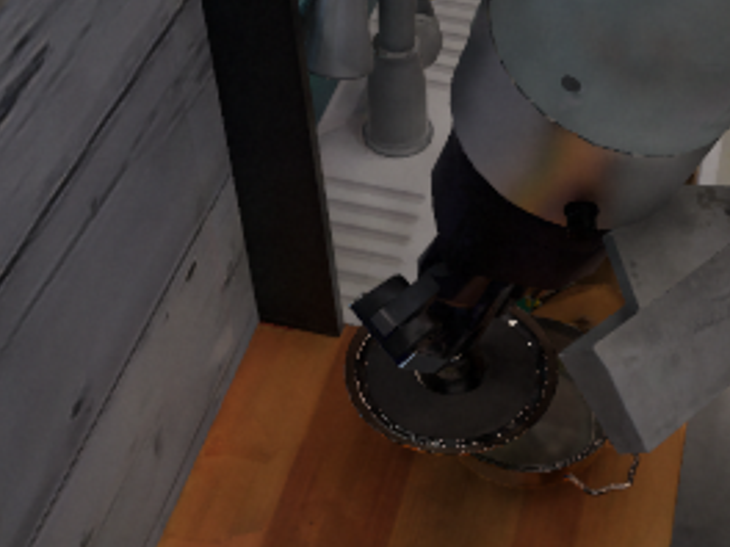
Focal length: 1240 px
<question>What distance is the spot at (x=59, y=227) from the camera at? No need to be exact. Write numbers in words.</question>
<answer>forty-seven centimetres</answer>
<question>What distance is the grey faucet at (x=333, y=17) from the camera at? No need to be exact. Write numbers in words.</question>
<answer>sixty-four centimetres</answer>
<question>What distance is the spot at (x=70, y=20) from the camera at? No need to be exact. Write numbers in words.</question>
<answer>forty-five centimetres</answer>
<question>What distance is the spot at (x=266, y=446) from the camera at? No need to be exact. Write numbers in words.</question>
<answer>sixty-six centimetres</answer>
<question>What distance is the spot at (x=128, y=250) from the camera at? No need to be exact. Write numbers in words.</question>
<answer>fifty-three centimetres</answer>
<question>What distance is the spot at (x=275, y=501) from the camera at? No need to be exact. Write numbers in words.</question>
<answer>sixty-four centimetres</answer>
